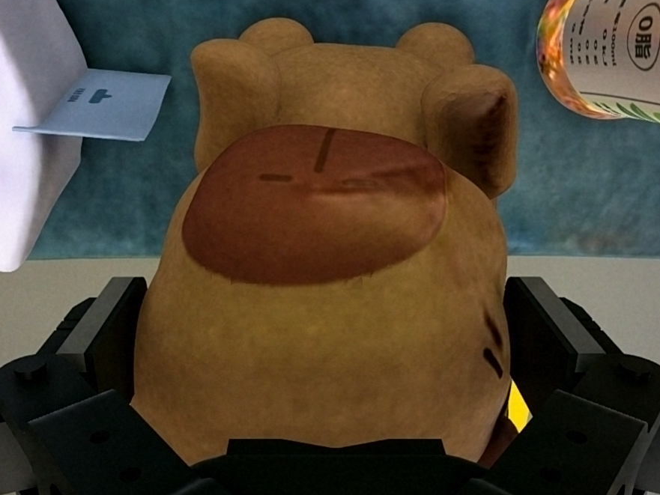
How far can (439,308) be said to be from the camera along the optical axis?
0.12m

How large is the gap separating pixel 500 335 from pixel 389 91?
86 millimetres

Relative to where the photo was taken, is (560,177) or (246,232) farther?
(560,177)

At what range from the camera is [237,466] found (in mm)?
82

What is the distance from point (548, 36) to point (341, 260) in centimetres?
17.7

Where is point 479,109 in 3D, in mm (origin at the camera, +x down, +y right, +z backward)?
(-36, 39, -159)

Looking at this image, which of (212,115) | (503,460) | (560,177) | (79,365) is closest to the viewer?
(503,460)

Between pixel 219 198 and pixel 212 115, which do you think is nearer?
pixel 219 198

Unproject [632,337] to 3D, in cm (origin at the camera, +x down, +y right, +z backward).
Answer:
(17.0, 57.3, -117.8)

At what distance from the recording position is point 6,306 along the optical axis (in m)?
1.12

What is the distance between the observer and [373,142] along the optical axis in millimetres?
139

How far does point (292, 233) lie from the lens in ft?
0.39

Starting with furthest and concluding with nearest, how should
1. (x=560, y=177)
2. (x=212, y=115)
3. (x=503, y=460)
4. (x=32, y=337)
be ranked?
(x=32, y=337), (x=560, y=177), (x=212, y=115), (x=503, y=460)

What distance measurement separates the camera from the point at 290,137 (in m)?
0.14

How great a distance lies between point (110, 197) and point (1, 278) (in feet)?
3.13

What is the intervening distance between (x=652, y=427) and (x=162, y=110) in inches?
9.37

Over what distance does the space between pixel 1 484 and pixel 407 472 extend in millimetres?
68

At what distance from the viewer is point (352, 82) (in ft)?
0.60

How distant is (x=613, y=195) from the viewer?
11.63 inches

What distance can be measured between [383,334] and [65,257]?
0.772ft

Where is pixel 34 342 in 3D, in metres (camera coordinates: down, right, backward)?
(0.181, -0.563, -1.149)

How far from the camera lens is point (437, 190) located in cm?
13.3

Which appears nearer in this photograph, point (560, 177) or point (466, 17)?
point (466, 17)
